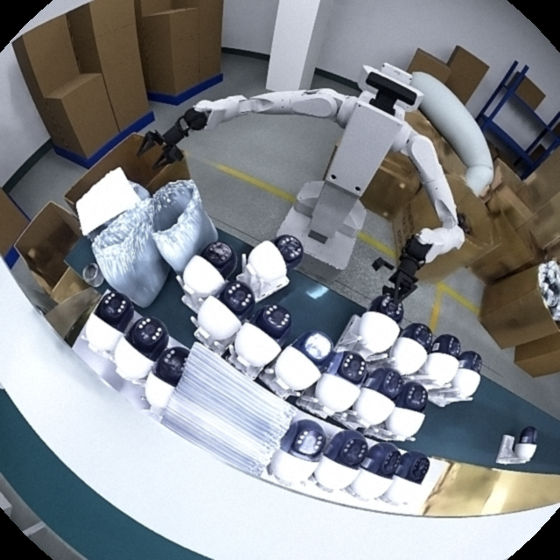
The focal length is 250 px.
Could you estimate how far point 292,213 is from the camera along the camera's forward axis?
65.00 inches

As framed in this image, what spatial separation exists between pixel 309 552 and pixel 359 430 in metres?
0.53

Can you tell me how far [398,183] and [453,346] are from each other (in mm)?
1484

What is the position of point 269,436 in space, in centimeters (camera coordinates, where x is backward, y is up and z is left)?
(-44.2, -32.2, 2.1)

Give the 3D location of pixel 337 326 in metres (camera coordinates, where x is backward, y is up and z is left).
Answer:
(-0.799, -0.155, -0.190)

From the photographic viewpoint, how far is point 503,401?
0.76 metres

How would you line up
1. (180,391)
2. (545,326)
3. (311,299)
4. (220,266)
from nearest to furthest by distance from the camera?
(180,391) < (220,266) < (311,299) < (545,326)

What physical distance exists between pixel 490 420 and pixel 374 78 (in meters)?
1.46

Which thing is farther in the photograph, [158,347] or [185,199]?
[185,199]

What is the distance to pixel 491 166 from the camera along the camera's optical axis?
1.41m

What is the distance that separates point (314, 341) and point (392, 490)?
49.5 cm

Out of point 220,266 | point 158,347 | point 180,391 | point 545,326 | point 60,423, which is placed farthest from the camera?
point 545,326

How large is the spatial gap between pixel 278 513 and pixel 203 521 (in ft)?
0.32

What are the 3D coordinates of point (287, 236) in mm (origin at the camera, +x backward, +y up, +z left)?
(-696, 123, -21)

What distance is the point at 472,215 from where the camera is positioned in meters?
1.46

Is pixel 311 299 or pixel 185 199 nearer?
pixel 185 199

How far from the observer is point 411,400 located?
56.7 cm

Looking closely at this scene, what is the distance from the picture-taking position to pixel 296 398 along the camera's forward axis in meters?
0.69

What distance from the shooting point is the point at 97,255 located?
21.35 inches

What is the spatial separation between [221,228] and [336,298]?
4.054ft

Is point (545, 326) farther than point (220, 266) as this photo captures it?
Yes

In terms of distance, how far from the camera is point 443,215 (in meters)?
0.92

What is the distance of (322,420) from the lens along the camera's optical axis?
0.66 meters
